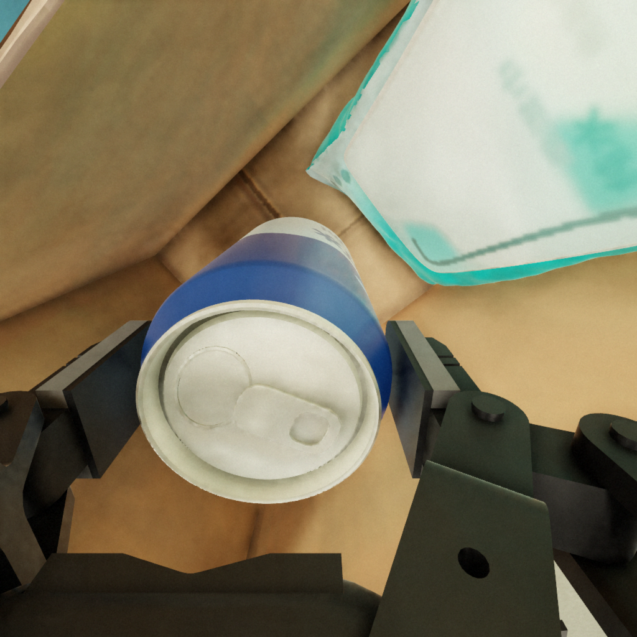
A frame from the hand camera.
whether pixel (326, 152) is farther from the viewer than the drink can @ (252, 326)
yes
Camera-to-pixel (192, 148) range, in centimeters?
10.6
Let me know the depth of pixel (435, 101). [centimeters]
8.3
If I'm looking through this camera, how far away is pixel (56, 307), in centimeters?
12.7
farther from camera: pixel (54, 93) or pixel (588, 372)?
pixel (588, 372)
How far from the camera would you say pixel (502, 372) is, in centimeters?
12.1
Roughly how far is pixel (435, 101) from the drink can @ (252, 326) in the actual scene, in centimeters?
7.1
